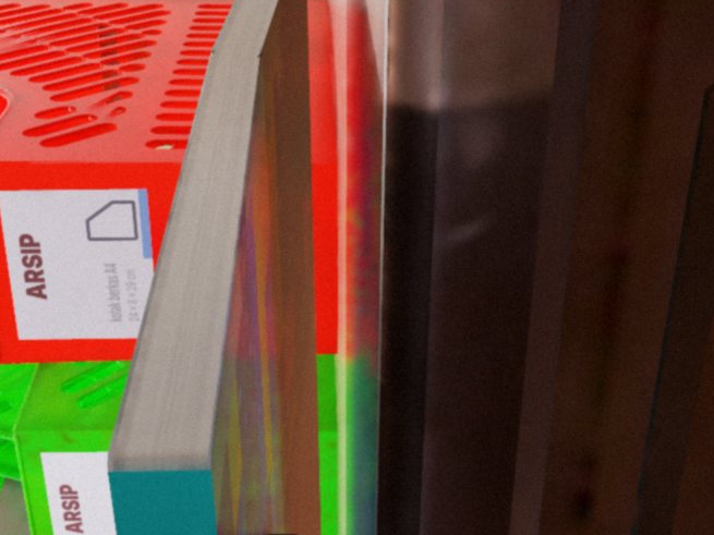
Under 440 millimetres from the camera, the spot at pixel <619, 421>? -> Yes.
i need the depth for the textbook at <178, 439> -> About 86 millimetres.
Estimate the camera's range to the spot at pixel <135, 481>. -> About 84 millimetres.
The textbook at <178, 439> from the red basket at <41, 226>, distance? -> About 309 millimetres.
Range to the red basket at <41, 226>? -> About 378 millimetres.
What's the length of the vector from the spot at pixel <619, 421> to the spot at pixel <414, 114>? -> About 88 millimetres.
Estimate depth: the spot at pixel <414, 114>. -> About 135 millimetres.
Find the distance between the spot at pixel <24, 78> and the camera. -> About 448 millimetres.
